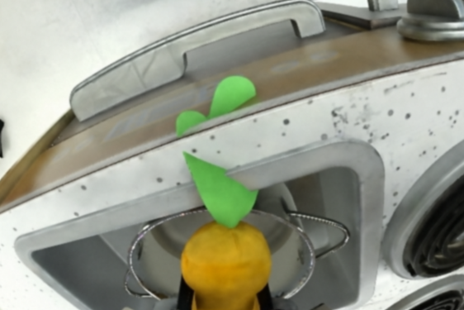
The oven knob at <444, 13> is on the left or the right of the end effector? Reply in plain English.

The side of the gripper that the oven knob at <444, 13> is on is the right.

